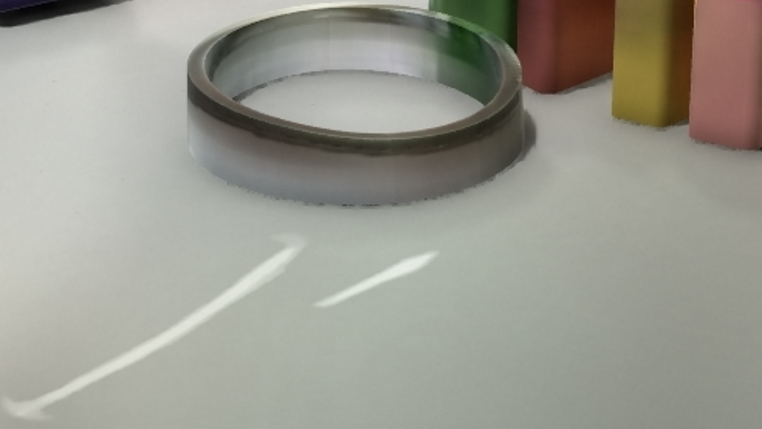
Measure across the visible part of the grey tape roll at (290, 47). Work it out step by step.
Real size ≈ 7.7 cm
Edge pixels: (187, 104), (523, 104)
Size in the image = 523 - 187 = 336 px
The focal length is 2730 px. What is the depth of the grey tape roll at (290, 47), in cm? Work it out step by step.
Distance = focal length × real size / size in the image = 2730 × 7.7 / 336 = 62.6 cm
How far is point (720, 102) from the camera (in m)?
0.633
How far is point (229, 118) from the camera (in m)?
0.611
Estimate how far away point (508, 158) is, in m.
0.624
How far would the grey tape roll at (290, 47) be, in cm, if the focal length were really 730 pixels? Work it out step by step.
Distance = focal length × real size / size in the image = 730 × 7.7 / 336 = 16.7 cm
